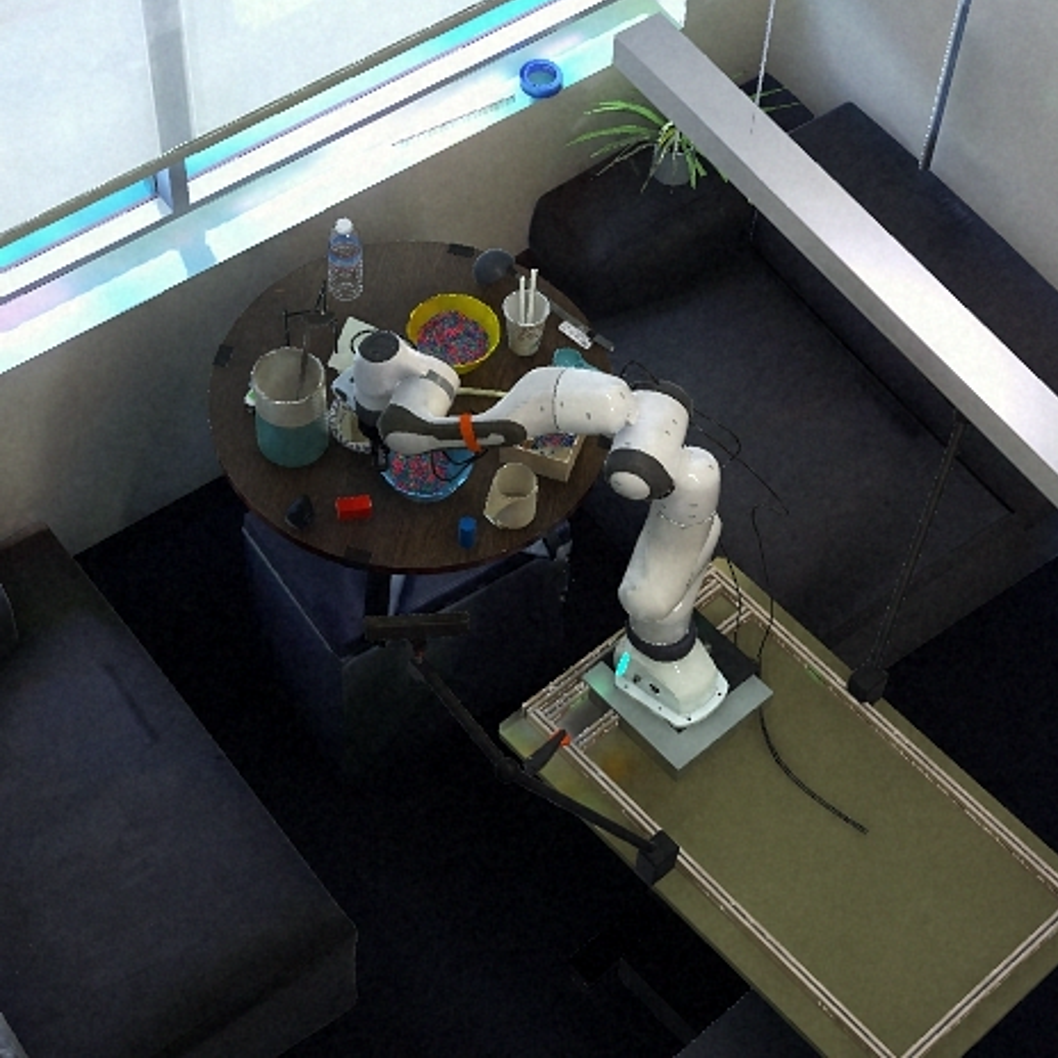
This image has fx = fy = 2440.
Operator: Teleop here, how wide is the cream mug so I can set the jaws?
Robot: ~0.09 metres
